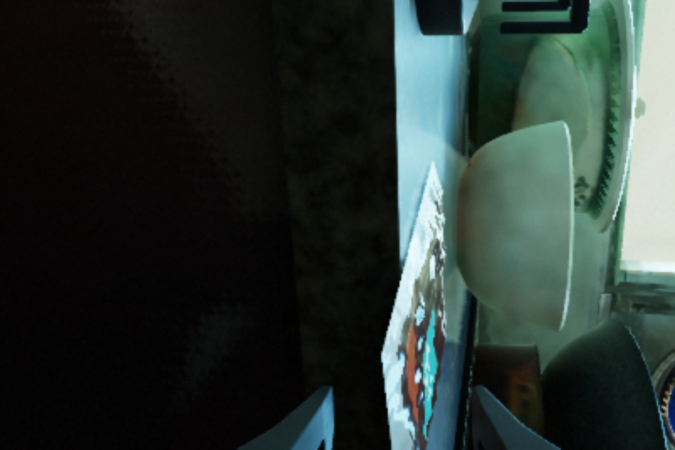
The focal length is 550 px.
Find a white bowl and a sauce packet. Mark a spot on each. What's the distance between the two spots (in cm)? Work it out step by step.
White bowl: at (499, 264), depth: about 37.1 cm
Sauce packet: at (413, 407), depth: about 18.6 cm
Offset across the image: about 6.1 cm
Depth offset = 37.1 - 18.6 = 18.5 cm
Distance = sqrt(offset across the image^2 + depth offset^2) = sqrt(6.1^2 + 18.5^2) = 19.5 cm
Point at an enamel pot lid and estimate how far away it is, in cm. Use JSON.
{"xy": [628, 81], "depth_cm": 45.8}
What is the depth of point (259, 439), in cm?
11.7
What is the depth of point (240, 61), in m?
0.204
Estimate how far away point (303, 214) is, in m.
0.186
